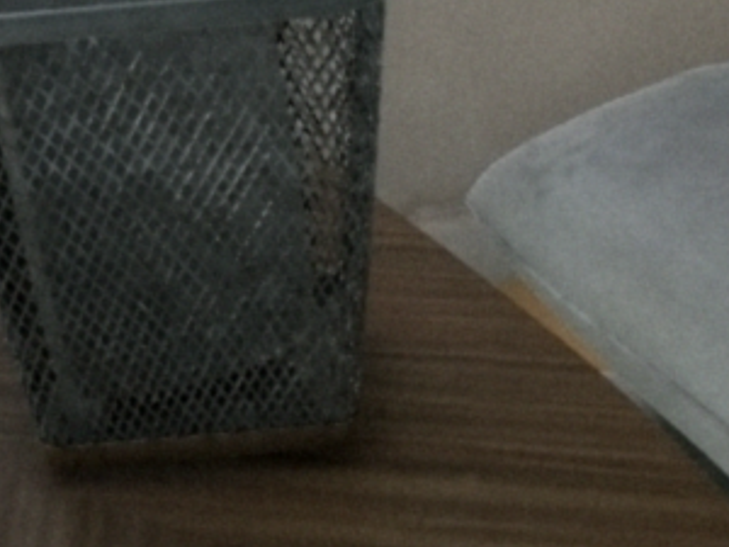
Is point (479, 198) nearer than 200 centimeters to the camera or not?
Yes
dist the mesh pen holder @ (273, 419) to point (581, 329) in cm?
60.7 centimeters
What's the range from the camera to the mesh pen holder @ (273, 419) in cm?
61.1 centimeters
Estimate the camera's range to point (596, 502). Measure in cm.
59.5 centimeters
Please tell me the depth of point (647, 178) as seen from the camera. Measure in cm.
120.0 centimeters
